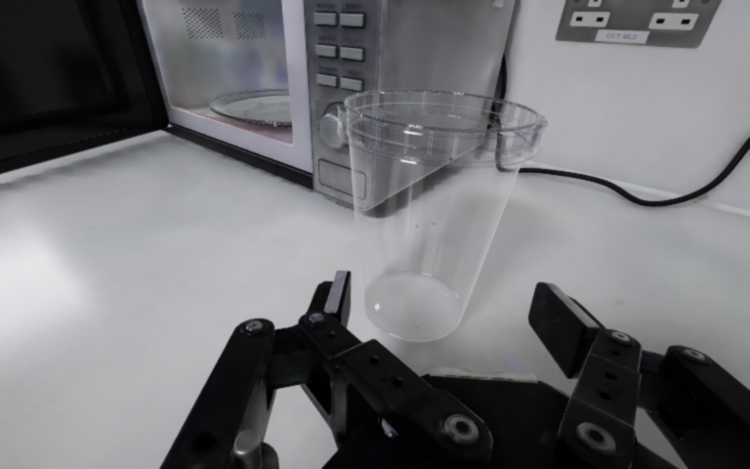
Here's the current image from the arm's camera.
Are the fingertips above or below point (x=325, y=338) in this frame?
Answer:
The fingertips appear above point (x=325, y=338) in the frame.
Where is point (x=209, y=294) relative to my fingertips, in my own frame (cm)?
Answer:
14.9 centimetres to the left, 4.1 centimetres down and 5.8 centimetres forward in the gripper frame.
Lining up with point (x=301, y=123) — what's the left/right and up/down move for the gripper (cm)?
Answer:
The move is 11.4 centimetres to the left and 7.2 centimetres up.
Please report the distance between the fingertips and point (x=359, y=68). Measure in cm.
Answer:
It measures 18.4 centimetres.
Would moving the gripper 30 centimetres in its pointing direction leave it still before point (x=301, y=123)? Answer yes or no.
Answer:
No
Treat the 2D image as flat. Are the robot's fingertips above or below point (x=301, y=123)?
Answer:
In the 2D image, the robot's fingertips are below point (x=301, y=123).
